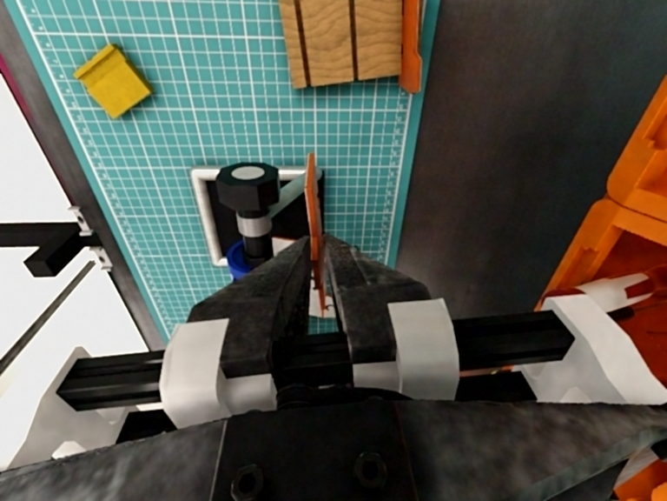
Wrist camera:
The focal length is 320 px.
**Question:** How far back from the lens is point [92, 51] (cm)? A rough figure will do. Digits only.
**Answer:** 23

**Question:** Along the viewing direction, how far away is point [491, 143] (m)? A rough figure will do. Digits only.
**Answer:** 0.30

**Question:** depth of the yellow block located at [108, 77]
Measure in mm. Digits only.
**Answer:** 236

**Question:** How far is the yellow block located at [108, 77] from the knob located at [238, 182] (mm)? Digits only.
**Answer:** 147

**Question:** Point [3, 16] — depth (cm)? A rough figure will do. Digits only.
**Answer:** 22

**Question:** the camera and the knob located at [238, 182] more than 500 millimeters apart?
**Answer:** no

